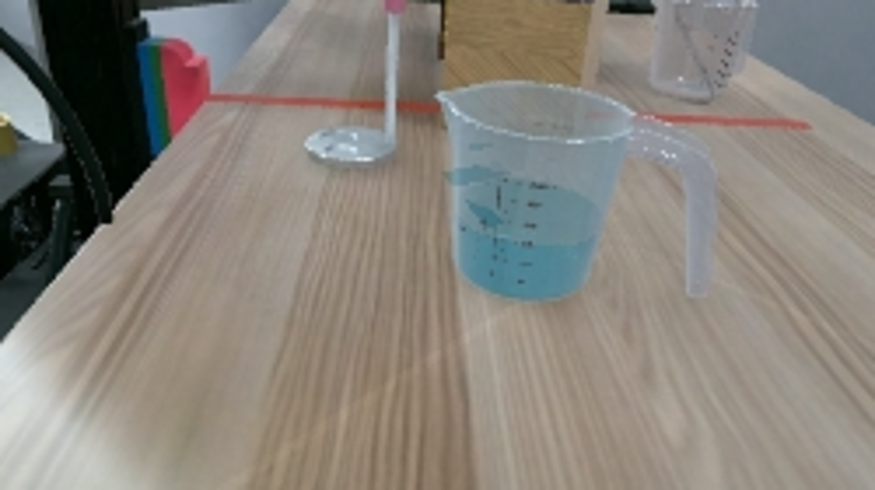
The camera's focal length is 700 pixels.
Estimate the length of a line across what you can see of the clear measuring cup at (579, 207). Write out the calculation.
Real size ~ 10.7 cm
Edge pixels: (576, 84), (581, 286)
Apparent size = sqrt((581 - 576)**2 + (286 - 84)**2) = 202 px
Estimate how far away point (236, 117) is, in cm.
57.1
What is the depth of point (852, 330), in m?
0.343
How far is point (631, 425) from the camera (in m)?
0.277
